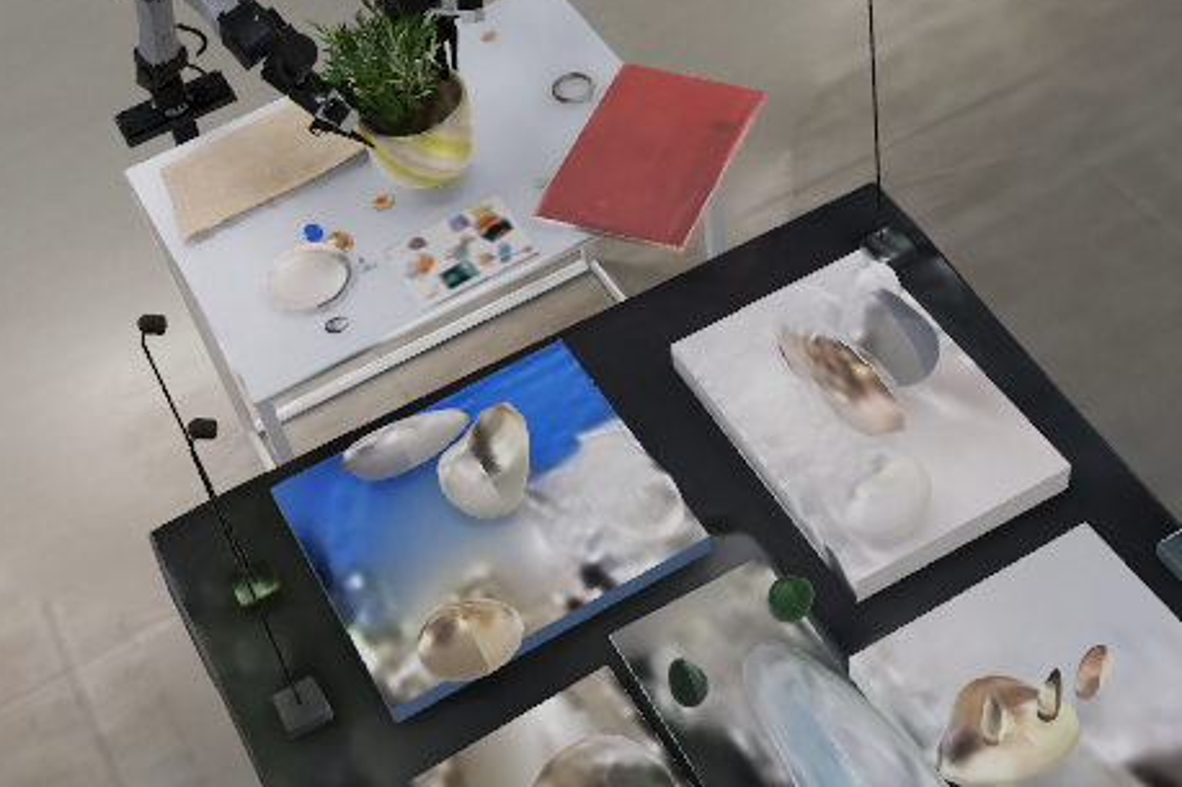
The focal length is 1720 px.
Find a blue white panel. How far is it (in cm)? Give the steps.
Pixel: (388, 527)
Endpoints: (333, 607), (636, 438)
Span in pixels = √((636 - 333)² + (607 - 438)²) = 347 px
Physical span ≈ 48.6 cm
Distance from the camera = focal length × physical span / span in pixels = 1720 × 48.6 / 347 = 240.9 cm
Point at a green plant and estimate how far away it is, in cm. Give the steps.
Pixel: (421, 132)
Endpoints: (358, 11), (461, 175)
Span in pixels = √((461 - 358)² + (175 - 11)²) = 194 px
Physical span ≈ 31.3 cm
Distance from the camera = focal length × physical span / span in pixels = 1720 × 31.3 / 194 = 277.5 cm
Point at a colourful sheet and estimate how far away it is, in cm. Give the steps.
Pixel: (442, 259)
Endpoints: (402, 281), (518, 223)
Span in pixels = √((518 - 402)² + (281 - 223)²) = 130 px
Physical span ≈ 21.0 cm
Distance from the camera = focal length × physical span / span in pixels = 1720 × 21.0 / 130 = 277.8 cm
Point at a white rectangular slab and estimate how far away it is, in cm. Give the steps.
Pixel: (891, 432)
Endpoints: (775, 291), (968, 541)
Span in pixels = √((968 - 775)² + (541 - 291)²) = 316 px
Physical span ≈ 44.6 cm
Distance from the camera = focal length × physical span / span in pixels = 1720 × 44.6 / 316 = 242.8 cm
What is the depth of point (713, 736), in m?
2.18
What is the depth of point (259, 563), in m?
2.44
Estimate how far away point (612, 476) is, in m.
2.41
